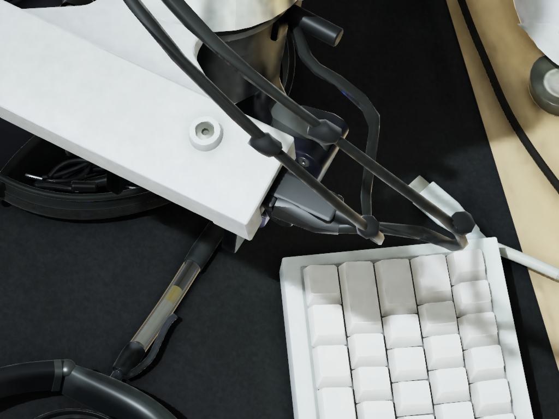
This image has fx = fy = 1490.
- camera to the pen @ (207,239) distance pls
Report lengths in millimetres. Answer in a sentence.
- From the lens, the pen @ (207,239) is about 797 mm away.
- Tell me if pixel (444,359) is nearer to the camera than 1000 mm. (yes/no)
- Yes.
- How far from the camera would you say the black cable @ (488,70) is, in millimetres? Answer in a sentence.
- The black cable @ (488,70) is at a depth of 902 mm.
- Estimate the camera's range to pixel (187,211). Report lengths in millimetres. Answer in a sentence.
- The range from the camera to pixel (187,211) is 820 mm.
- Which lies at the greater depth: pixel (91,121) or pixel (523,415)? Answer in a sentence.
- Given pixel (91,121) and pixel (523,415), the farther one from the lens is pixel (523,415).
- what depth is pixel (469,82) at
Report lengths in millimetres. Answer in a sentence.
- From the lens, pixel (469,82) is about 897 mm away.
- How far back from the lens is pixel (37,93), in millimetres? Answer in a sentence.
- From the lens, pixel (37,93) is about 539 mm away.
